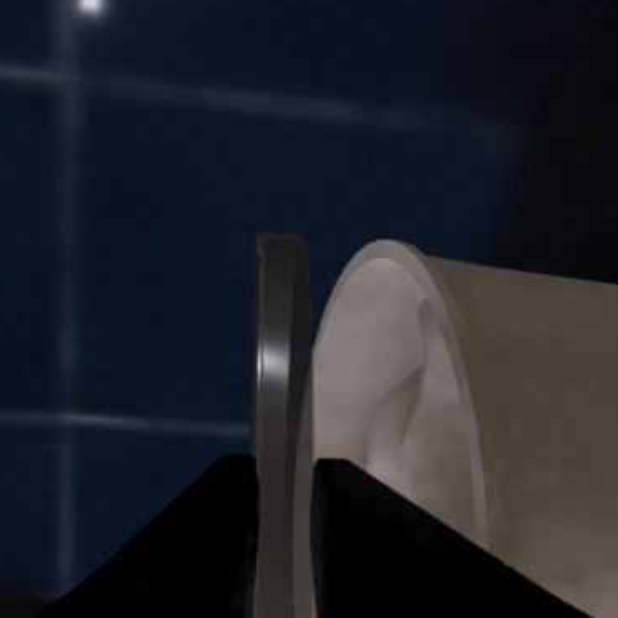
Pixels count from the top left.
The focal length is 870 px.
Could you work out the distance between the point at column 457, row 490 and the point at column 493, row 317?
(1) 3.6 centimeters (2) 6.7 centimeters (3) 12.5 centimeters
(2) 6.7 centimeters
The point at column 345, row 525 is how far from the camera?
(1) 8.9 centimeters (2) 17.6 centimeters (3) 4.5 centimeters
(1) 8.9 centimeters
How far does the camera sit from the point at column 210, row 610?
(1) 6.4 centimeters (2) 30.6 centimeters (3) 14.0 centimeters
(1) 6.4 centimeters
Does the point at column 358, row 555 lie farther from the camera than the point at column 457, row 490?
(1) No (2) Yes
(1) No
